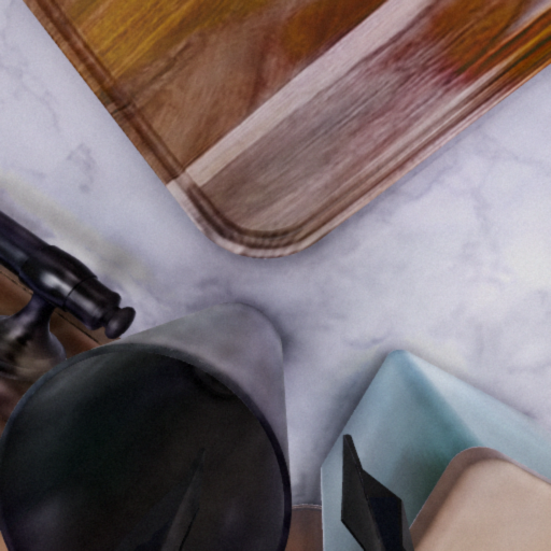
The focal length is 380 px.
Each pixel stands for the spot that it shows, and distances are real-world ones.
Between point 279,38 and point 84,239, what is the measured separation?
18.9 cm

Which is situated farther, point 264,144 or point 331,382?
point 331,382

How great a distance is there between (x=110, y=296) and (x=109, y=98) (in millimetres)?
141

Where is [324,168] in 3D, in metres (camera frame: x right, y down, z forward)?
(0.031, -0.068, 0.239)

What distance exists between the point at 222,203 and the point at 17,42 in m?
0.189

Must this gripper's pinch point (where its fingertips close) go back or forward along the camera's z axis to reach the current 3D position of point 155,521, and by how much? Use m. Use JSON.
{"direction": "back", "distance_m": 0.036}

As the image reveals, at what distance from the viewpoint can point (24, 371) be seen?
0.603ft

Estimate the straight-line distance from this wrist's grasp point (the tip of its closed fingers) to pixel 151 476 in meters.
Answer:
0.090

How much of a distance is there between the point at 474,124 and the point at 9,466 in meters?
0.292

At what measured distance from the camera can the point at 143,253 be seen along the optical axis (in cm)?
27.0

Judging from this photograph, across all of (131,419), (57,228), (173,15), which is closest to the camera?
(131,419)

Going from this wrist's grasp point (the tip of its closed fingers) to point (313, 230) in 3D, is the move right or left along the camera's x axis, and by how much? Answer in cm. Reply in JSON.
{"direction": "right", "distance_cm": 2.5}

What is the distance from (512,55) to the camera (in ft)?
0.740

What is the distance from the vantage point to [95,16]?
0.801ft

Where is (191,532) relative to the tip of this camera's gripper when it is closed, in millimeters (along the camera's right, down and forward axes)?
(-33, 44, 37)

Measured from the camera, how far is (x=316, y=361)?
26.5 cm

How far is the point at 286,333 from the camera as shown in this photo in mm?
266

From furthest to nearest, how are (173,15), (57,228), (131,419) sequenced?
(57,228), (173,15), (131,419)

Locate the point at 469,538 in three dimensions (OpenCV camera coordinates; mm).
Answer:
(61, 83, 119)

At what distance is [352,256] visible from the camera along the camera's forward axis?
0.846ft

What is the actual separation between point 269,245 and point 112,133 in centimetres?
13.8

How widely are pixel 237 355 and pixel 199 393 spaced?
0.143 metres

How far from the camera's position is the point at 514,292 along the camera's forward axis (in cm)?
25.0

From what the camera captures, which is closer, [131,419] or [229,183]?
[131,419]

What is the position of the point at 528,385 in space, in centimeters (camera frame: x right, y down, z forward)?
(17.0, 7.4, 25.4)

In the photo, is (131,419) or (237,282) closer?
(131,419)

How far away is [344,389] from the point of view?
0.265 m
